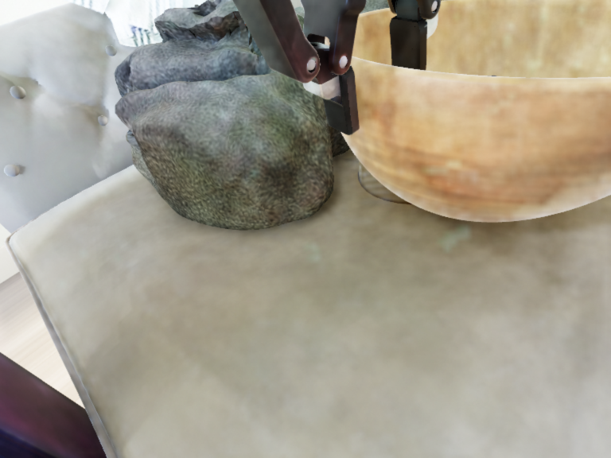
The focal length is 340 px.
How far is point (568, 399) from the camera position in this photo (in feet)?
0.589

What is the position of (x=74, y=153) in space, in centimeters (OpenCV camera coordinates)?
(-40.7, -13.3, 59.2)

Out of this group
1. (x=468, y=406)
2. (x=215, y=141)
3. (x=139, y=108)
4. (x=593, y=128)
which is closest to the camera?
(x=593, y=128)

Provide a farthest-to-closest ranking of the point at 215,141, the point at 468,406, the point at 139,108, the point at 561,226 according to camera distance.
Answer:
the point at 139,108 → the point at 215,141 → the point at 561,226 → the point at 468,406

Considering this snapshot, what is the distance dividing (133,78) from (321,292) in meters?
0.314

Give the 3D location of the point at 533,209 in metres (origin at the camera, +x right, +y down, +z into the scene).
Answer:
(0.145, -0.012, 0.213)

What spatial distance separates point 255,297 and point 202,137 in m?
0.163

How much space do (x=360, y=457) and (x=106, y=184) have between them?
586mm

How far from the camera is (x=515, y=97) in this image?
152 millimetres

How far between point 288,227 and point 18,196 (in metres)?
0.508

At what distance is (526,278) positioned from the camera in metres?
0.240

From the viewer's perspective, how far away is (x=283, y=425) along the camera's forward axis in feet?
0.649

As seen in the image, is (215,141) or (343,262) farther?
(215,141)

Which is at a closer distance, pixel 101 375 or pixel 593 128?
pixel 593 128

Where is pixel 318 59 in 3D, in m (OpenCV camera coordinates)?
(0.006, -0.076, 0.151)

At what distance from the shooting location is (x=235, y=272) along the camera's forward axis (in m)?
0.318

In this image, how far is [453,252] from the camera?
27.5 centimetres

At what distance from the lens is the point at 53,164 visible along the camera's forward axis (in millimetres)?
578

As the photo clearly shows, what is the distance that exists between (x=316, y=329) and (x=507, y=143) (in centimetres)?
16.8

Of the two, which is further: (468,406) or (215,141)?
(215,141)

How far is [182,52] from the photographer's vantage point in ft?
1.187

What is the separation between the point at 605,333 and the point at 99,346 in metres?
0.384

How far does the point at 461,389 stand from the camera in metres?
0.192
